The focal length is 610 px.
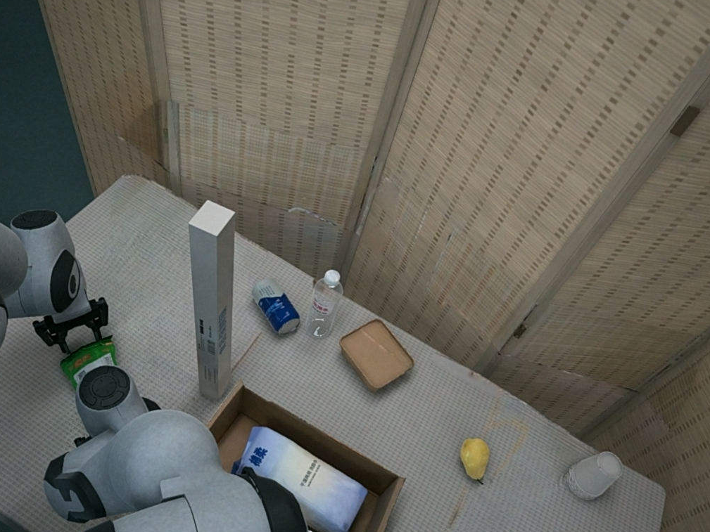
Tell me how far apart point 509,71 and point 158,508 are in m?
0.919

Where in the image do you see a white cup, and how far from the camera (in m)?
(593, 478), 1.196 m

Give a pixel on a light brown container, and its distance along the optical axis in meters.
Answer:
[378, 358], 1.310 meters

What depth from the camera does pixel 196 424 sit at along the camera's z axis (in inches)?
24.28

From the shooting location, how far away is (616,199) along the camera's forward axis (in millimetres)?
1037

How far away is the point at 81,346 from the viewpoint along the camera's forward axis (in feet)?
4.012

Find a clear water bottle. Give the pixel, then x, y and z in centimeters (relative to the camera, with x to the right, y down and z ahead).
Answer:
(328, 308), at (-5.4, 8.8, 125.7)

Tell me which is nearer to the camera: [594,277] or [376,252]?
[594,277]

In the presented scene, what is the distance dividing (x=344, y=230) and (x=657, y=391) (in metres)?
0.935

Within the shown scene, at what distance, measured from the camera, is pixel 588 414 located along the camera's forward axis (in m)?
1.748

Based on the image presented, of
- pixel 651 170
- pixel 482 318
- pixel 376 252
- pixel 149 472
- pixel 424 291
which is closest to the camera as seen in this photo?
pixel 149 472

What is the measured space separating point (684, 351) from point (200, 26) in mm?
1324

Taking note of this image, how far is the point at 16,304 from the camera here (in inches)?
37.62

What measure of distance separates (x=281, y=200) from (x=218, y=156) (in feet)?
0.696

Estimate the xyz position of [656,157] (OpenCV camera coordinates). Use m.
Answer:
(0.477, -0.172, 0.955)

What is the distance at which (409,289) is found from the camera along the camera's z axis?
1.663 metres

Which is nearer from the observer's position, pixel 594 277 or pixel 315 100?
pixel 594 277

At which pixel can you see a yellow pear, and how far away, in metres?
(471, 461), 1.208 metres

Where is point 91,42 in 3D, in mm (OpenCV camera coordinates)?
(-659, -561, 1519)

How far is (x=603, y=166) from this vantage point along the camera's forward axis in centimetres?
103.1

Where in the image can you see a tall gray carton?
[212, 286]

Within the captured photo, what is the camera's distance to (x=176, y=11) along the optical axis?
4.129 feet
